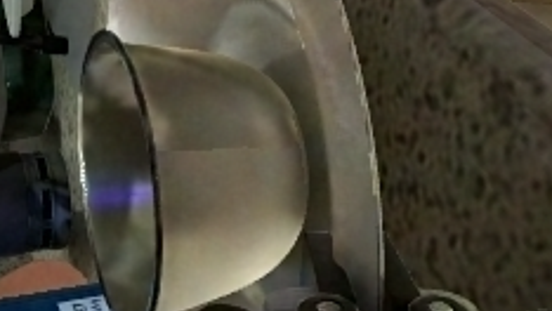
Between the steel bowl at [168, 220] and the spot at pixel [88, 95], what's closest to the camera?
the steel bowl at [168, 220]
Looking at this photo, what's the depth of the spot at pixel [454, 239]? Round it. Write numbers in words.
nineteen centimetres
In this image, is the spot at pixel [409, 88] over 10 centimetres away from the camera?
yes
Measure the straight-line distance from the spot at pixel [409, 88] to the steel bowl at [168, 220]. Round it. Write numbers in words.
eight centimetres
